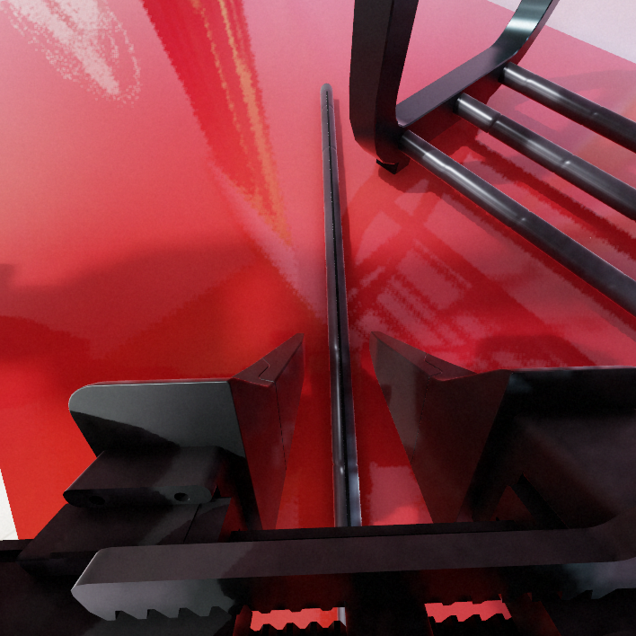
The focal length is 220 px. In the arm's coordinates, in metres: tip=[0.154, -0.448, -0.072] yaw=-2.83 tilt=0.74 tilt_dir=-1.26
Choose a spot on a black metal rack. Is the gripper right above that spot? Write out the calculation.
Black metal rack: pixel (381, 116)
Where the gripper would land: (336, 345)
Gap right in the image ≈ 0.026 m
Gap up in the image ≈ 0.109 m
Image right, in the arm's axes = (cos(yaw), sin(yaw)) = (cos(-2.83), sin(-2.83)) = (-0.952, -0.307)
Image up, in the arm's axes = (-sin(yaw), cos(yaw)) = (0.307, -0.952)
Move = gap right * image right + gap up * image up = 0.026 * (-0.952, -0.307) + 0.109 * (0.307, -0.952) = (0.009, -0.112) m
New position = tip + move = (0.154, -0.448) + (0.009, -0.112) = (0.163, -0.560) m
Distance to move = sqrt(0.009^2 + (-0.112)^2) = 0.112 m
Lined up (within 0.02 m)? 0.112 >= 0.02, so no
